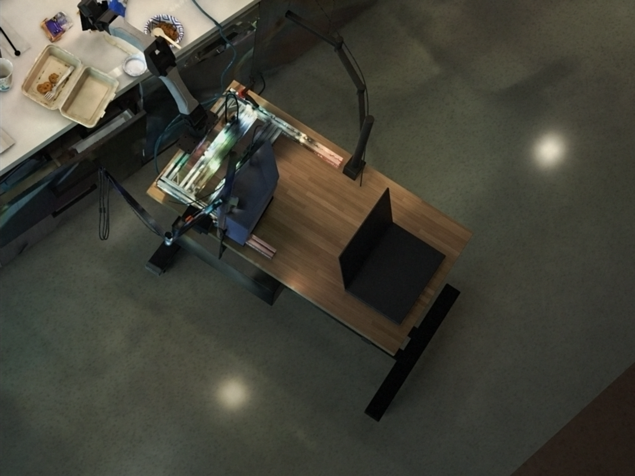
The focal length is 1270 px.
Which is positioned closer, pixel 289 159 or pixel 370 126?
pixel 370 126

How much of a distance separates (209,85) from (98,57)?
0.643m

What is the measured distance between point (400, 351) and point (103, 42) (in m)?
1.762

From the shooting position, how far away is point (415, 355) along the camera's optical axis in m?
5.365

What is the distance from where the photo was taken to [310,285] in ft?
15.538

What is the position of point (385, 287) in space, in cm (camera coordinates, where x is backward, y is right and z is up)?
(-473.9, 25.5, -18.5)

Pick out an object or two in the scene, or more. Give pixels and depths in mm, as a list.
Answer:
- small white dish [136, 61]: 4867 mm
- beige clamshell food container [81, 100]: 4771 mm
- small purple snack bag [53, 33]: 4840 mm
- blue patterned bowl [149, 29]: 4905 mm

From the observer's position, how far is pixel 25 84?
4711mm

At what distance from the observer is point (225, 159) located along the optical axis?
16.058 ft

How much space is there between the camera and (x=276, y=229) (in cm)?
480.7

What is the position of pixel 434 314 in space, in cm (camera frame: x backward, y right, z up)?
(-544.6, 50.4, -32.9)

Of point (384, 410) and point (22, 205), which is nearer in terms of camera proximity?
point (22, 205)

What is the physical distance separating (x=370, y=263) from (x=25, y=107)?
1.419m

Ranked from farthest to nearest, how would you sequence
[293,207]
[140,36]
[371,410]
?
1. [371,410]
2. [293,207]
3. [140,36]

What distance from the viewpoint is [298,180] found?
16.060 feet

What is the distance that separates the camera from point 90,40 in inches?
192.21

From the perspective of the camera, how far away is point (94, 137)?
5.037 metres

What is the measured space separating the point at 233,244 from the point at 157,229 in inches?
16.62
